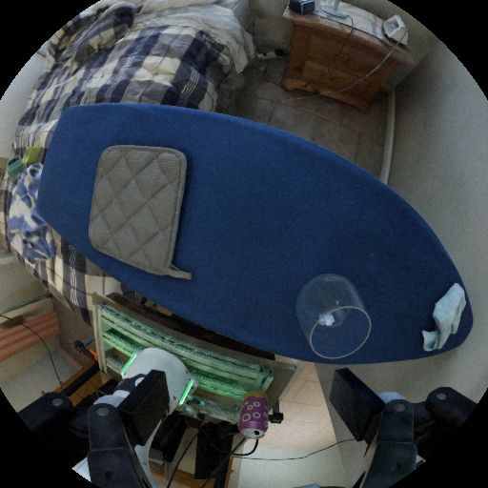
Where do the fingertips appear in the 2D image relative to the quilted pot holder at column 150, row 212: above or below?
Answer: below
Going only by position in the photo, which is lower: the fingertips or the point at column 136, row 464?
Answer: the point at column 136, row 464
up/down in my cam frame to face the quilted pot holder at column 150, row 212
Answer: up
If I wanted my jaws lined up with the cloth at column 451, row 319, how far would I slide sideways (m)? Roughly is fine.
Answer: 0.39m to the right
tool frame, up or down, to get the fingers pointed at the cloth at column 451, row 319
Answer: down
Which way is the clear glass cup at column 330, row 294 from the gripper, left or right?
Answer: right
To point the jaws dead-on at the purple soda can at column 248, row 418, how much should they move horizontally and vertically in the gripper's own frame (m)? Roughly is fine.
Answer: 0.01m to the right / 0.26m down
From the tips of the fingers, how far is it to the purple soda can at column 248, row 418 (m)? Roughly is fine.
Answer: 0.34m
